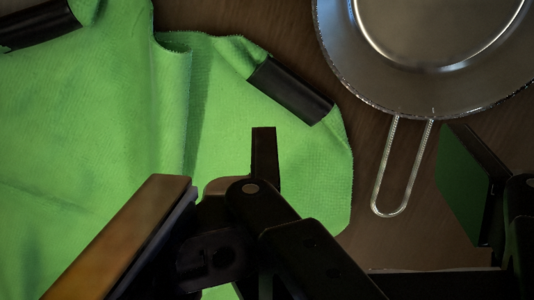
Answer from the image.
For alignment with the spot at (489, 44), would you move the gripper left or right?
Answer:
Right
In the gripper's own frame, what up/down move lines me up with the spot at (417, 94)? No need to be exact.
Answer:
Down 3 centimeters
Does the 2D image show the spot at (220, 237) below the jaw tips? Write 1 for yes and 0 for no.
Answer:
1
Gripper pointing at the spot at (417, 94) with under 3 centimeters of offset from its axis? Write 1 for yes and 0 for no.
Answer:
0
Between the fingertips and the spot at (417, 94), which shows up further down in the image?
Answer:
The fingertips
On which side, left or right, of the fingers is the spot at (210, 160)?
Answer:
Left
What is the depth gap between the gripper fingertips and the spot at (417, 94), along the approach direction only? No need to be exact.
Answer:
12 centimeters
